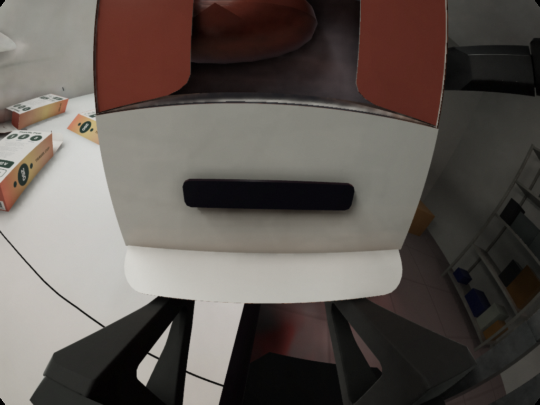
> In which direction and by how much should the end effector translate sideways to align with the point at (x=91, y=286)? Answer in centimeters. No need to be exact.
20 centimeters left
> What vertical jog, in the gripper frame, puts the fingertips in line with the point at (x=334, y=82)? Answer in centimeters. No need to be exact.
9 centimeters up
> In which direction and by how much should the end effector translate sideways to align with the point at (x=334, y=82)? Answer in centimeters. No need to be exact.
3 centimeters right
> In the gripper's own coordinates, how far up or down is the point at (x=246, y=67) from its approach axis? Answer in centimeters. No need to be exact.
10 centimeters up
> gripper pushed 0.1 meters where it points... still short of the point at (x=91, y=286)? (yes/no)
No
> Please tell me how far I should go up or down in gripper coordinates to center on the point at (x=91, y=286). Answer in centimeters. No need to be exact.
9 centimeters down
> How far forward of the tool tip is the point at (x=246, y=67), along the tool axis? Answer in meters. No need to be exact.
0.01 meters
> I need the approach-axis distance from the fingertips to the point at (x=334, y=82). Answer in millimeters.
10 millimeters
